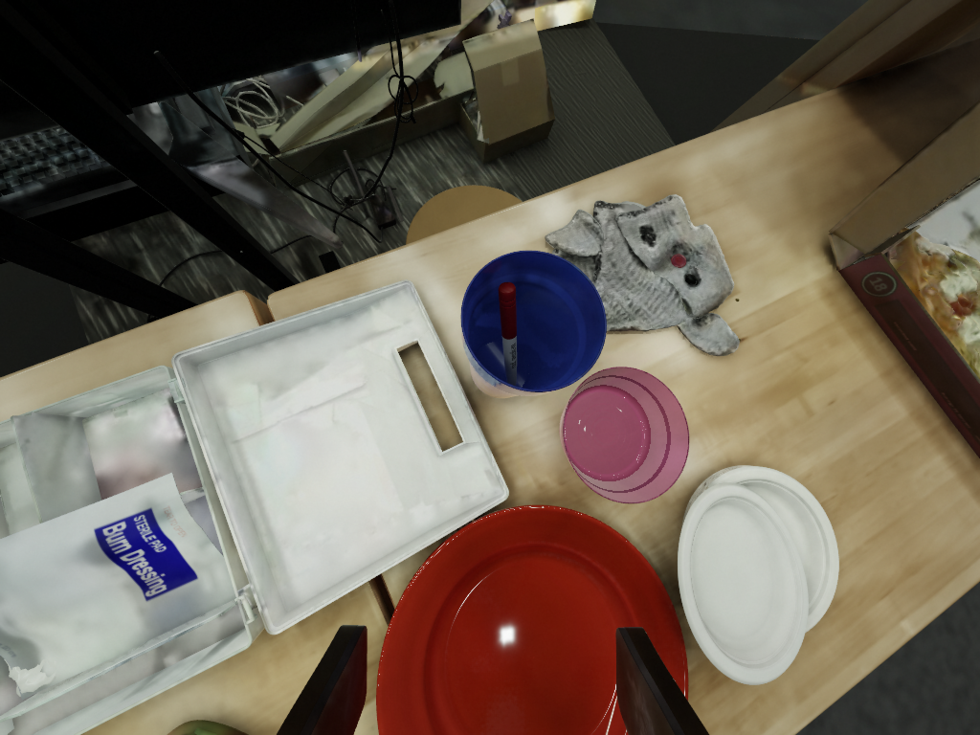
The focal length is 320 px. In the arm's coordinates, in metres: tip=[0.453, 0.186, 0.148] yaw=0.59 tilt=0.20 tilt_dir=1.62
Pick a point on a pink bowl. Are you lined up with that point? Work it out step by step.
Pink bowl: at (608, 428)
Spot straight below the gripper: (467, 495)
Offset right in the picture ≈ 0.143 m
Offset up in the picture ≈ 0.063 m
Picture right, in the arm's axes = (cos(yaw), sin(yaw)) = (cos(0.59), sin(0.59)) = (0.831, 0.556)
Picture up, in the arm's axes = (-sin(yaw), cos(yaw)) = (-0.556, 0.831)
Move = offset right * picture right + offset up * picture up = 0.143 * (0.831, 0.556) + 0.063 * (-0.556, 0.831) = (0.084, 0.132) m
New position = tip + move = (0.453, 0.186) + (0.084, 0.132) = (0.537, 0.318) m
Distance to move = sqrt(0.084^2 + 0.132^2) = 0.156 m
Lined up (within 0.02 m)? 0.156 >= 0.02, so no
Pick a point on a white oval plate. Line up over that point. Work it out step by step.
White oval plate: at (755, 567)
Spot straight below the gripper: (467, 495)
Offset right in the picture ≈ 0.273 m
Offset up in the picture ≈ -0.066 m
Picture right, in the arm's axes = (cos(yaw), sin(yaw)) = (cos(0.59), sin(0.59)) = (0.831, 0.556)
Picture up, in the arm's axes = (-sin(yaw), cos(yaw)) = (-0.556, 0.831)
Move = offset right * picture right + offset up * picture up = 0.273 * (0.831, 0.556) + (-0.066) * (-0.556, 0.831) = (0.264, 0.097) m
New position = tip + move = (0.453, 0.186) + (0.264, 0.097) = (0.717, 0.283) m
Distance to move = sqrt(0.264^2 + 0.097^2) = 0.281 m
Lined up before the move (within 0.02 m)? 0.281 >= 0.02, so no
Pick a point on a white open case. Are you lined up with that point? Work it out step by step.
White open case: at (281, 497)
Spot straight below the gripper: (467, 495)
Offset right in the picture ≈ -0.160 m
Offset up in the picture ≈ 0.004 m
Picture right, in the arm's axes = (cos(yaw), sin(yaw)) = (cos(0.59), sin(0.59)) = (0.831, 0.556)
Picture up, in the arm's axes = (-sin(yaw), cos(yaw)) = (-0.556, 0.831)
Move = offset right * picture right + offset up * picture up = -0.160 * (0.831, 0.556) + 0.004 * (-0.556, 0.831) = (-0.135, -0.086) m
New position = tip + move = (0.453, 0.186) + (-0.135, -0.086) = (0.318, 0.100) m
Distance to move = sqrt((-0.135)^2 + (-0.086)^2) = 0.160 m
Lined up (within 0.02 m)? 0.160 >= 0.02, so no
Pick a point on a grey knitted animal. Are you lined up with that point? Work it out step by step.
Grey knitted animal: at (654, 256)
Spot straight below the gripper: (467, 495)
Offset right in the picture ≈ 0.211 m
Offset up in the picture ≈ 0.256 m
Picture right, in the arm's axes = (cos(yaw), sin(yaw)) = (cos(0.59), sin(0.59)) = (0.831, 0.556)
Picture up, in the arm's axes = (-sin(yaw), cos(yaw)) = (-0.556, 0.831)
Move = offset right * picture right + offset up * picture up = 0.211 * (0.831, 0.556) + 0.256 * (-0.556, 0.831) = (0.033, 0.330) m
New position = tip + move = (0.453, 0.186) + (0.033, 0.330) = (0.486, 0.516) m
Distance to move = sqrt(0.033^2 + 0.330^2) = 0.332 m
Lined up (within 0.02 m)? 0.332 >= 0.02, so no
